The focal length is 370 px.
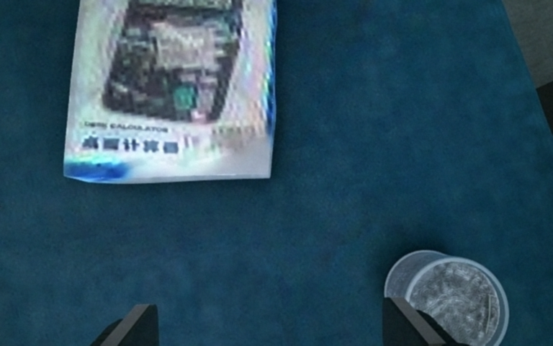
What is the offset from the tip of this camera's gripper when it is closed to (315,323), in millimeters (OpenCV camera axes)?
(28, 43, 102)

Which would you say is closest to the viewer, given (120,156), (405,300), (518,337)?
(405,300)

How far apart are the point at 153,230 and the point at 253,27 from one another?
0.150 m

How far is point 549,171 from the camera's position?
257 mm

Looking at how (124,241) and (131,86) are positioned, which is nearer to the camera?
(131,86)

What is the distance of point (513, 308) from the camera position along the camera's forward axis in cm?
24.9

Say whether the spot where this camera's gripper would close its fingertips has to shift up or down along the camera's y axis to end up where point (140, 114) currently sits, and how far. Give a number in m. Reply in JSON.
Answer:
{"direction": "up", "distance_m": 0.094}

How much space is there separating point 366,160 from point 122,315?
0.197m

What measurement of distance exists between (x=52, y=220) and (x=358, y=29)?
9.96 inches

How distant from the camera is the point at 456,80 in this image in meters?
0.263

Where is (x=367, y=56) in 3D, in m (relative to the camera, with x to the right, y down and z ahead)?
(0.065, -0.083, 0.264)

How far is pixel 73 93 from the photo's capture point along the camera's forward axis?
229mm

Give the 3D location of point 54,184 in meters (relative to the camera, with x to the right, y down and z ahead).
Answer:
(-0.154, 0.008, 0.256)

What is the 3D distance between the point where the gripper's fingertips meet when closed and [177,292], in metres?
0.124

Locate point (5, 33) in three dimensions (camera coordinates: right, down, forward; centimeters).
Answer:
(-19.5, -10.0, 26.6)

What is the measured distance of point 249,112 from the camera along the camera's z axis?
0.229 metres

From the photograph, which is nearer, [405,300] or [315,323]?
[405,300]

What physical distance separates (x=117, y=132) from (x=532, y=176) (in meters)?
0.278

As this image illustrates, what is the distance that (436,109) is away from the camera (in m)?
0.261

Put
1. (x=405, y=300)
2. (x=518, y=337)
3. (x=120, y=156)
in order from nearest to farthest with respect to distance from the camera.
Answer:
(x=405, y=300), (x=120, y=156), (x=518, y=337)

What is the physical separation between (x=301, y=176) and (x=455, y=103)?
121 mm

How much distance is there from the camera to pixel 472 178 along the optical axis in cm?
25.6

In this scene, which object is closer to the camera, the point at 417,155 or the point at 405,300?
the point at 405,300

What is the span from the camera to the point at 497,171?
0.257m

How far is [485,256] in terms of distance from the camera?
0.825ft

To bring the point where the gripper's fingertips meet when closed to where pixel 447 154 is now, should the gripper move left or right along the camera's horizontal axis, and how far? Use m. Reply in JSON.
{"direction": "right", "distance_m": 0.122}

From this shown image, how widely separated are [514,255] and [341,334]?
0.424ft
